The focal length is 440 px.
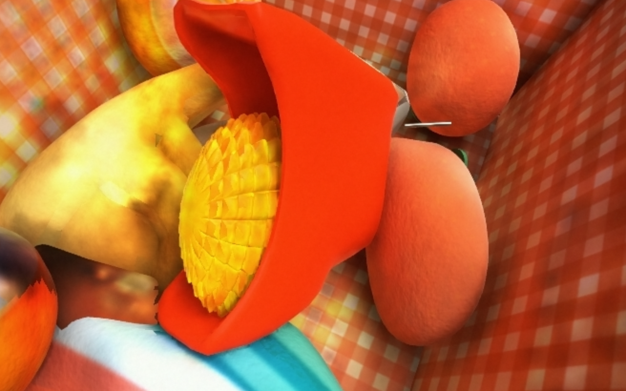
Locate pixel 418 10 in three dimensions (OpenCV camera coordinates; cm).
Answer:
(4.8, -8.6, 20.7)

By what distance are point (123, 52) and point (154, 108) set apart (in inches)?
1.67

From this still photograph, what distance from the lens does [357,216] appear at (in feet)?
0.432

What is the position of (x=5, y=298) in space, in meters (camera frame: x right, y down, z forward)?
(-0.059, 0.020, 0.080)

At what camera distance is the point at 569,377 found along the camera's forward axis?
3.55 inches

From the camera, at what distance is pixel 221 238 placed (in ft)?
0.312

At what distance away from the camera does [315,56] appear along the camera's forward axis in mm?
95

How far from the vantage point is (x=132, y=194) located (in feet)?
0.389

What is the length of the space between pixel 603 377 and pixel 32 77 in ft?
0.520

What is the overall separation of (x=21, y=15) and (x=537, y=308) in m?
0.157

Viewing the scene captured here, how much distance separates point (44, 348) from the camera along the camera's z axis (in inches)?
3.52

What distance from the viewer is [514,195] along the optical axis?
0.155 meters

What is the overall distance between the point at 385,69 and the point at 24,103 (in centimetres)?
16.4

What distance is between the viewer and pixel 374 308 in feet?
0.536

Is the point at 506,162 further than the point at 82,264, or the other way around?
the point at 506,162

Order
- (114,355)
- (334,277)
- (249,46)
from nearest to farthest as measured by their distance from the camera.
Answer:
(114,355)
(249,46)
(334,277)

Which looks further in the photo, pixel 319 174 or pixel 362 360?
pixel 362 360
